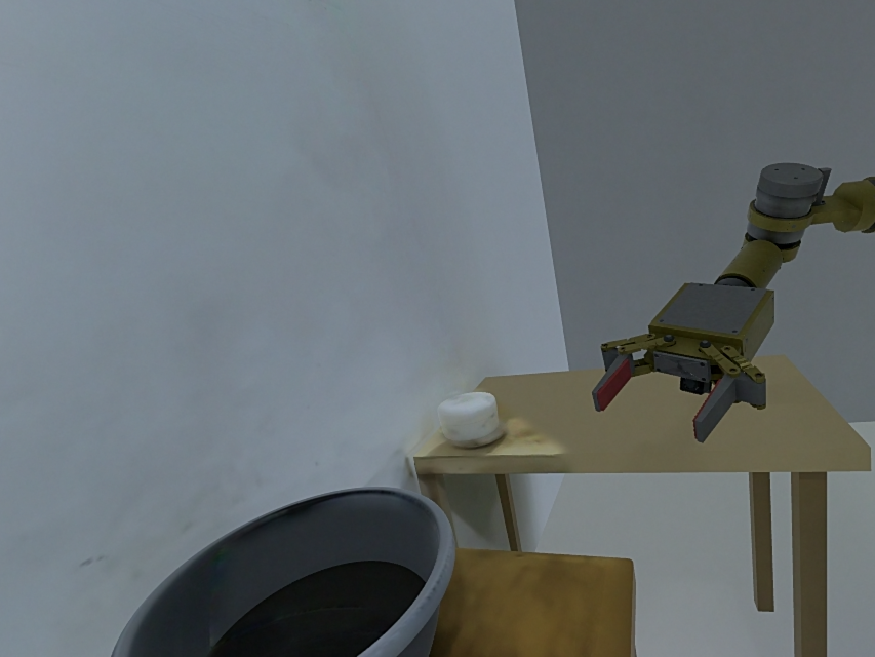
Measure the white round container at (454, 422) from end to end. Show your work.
Actual size ≈ 12.9 cm
Edge pixels: (440, 423), (497, 409)
Apparent size = √((497 - 440)² + (423 - 409)²) = 59 px
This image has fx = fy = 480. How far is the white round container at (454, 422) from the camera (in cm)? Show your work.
Distance from the camera = focal length × actual size / apparent size = 480 × 12.9 / 59 = 104.9 cm
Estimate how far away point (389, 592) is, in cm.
55.2
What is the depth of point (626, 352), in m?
0.478
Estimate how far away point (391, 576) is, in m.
0.579
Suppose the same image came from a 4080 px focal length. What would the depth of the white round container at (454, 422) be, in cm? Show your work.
Distance from the camera = focal length × actual size / apparent size = 4080 × 12.9 / 59 = 892.1 cm
